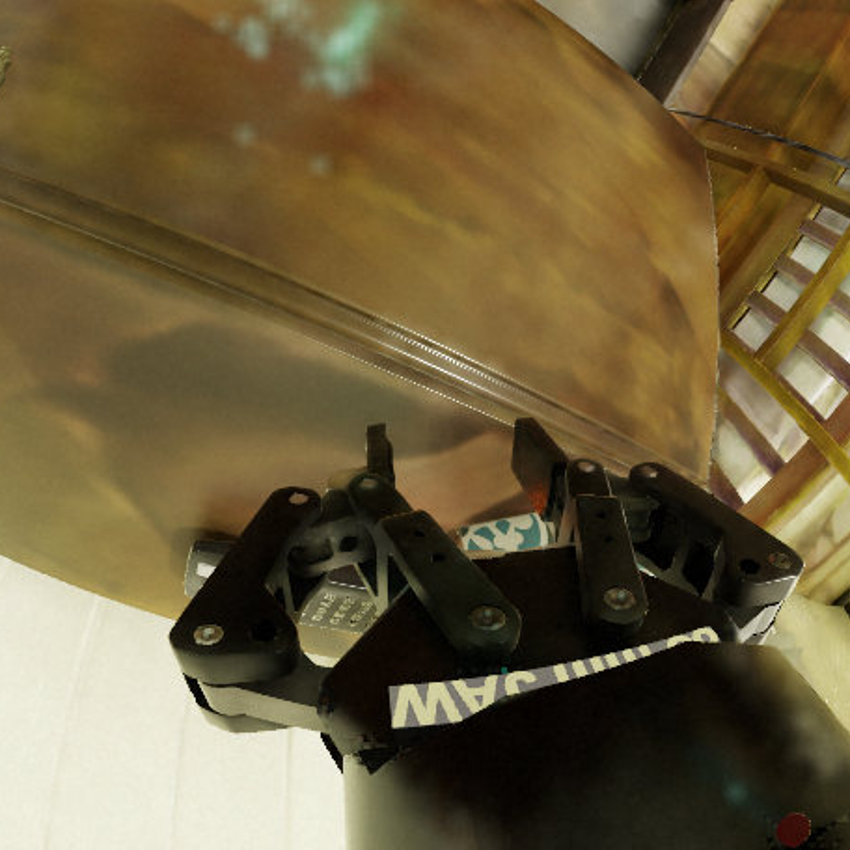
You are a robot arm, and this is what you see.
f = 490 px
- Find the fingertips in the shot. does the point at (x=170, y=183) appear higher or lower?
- Higher.
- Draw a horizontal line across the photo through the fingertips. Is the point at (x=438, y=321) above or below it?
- Above.
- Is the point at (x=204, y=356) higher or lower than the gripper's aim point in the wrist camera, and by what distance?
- Up by 2.3cm.
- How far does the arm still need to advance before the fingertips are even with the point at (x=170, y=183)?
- 3.8cm.
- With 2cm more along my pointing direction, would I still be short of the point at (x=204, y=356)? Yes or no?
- Yes.
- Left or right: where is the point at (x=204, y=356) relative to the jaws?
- Left.
